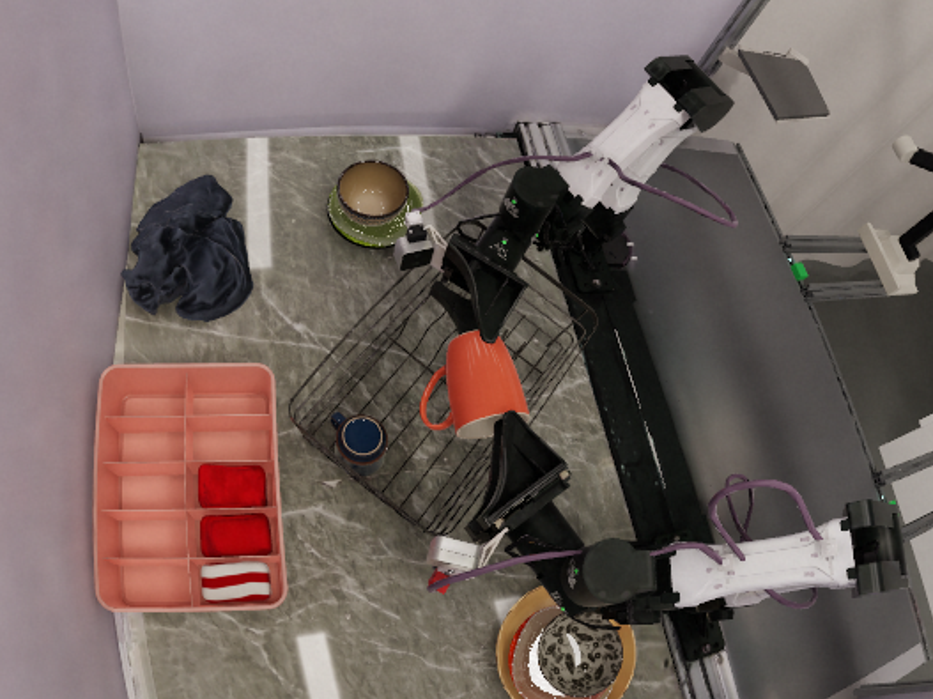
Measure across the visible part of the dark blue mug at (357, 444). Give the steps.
Real span ~ 6.3 cm
Endpoints: (336, 442), (387, 449)
Span in pixels = sqrt((387 - 336)**2 + (449 - 442)**2) = 51 px
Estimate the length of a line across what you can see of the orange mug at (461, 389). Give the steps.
Real span ~ 11.5 cm
Endpoints: (419, 404), (516, 371)
Span in pixels = sqrt((516 - 419)**2 + (404 - 371)**2) = 102 px
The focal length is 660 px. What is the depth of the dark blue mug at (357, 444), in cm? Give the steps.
Depth = focal length * real span / span in pixels = 660 * 6.3 / 51 = 81.5 cm
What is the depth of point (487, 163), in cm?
116.6
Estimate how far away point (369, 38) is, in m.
0.96
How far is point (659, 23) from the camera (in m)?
1.10
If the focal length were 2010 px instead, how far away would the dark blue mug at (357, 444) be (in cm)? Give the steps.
Depth = focal length * real span / span in pixels = 2010 * 6.3 / 51 = 248.3 cm
